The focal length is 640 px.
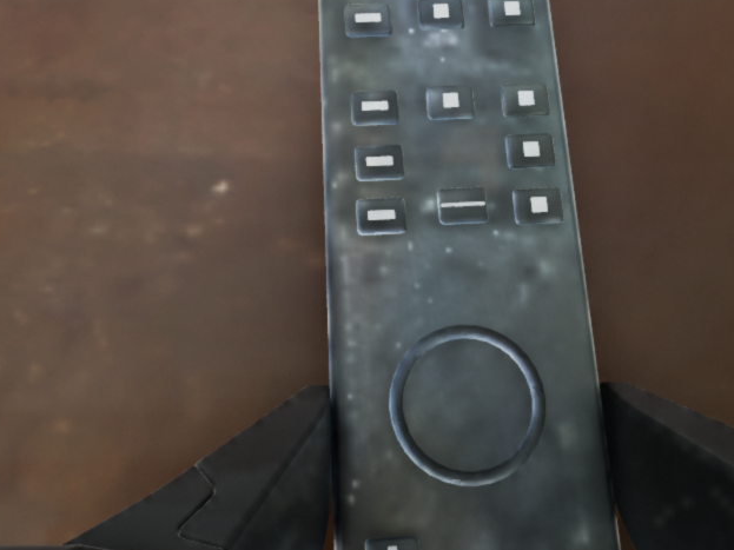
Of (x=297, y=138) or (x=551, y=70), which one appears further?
(x=297, y=138)

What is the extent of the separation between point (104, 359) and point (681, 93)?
155 millimetres

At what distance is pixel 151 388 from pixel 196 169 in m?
0.053

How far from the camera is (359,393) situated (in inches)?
3.82

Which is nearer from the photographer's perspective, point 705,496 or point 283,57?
point 705,496

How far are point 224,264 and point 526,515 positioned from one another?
89 millimetres

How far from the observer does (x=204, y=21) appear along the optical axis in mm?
164

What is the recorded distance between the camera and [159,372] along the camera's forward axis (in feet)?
0.478

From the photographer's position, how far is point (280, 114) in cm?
15.9

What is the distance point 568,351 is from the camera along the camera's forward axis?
0.325ft

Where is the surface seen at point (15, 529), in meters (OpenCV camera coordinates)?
(-0.076, 0.055, 0.139)

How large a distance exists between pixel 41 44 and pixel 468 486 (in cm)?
15.0

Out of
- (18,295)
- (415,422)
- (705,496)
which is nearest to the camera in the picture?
(705,496)

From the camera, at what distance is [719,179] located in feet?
0.511

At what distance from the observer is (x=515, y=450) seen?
0.315 feet

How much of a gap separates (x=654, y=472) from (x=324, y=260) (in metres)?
0.088

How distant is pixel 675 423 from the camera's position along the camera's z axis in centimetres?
8.3

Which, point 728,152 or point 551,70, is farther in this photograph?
point 728,152

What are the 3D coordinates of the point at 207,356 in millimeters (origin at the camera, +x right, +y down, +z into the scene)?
(-37, 19, 147)

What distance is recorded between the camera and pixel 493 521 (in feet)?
0.309

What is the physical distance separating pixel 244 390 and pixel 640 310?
0.094 metres

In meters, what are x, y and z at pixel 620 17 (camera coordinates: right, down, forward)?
(0.065, -0.067, 0.165)

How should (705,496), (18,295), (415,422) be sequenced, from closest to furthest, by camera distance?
(705,496), (415,422), (18,295)
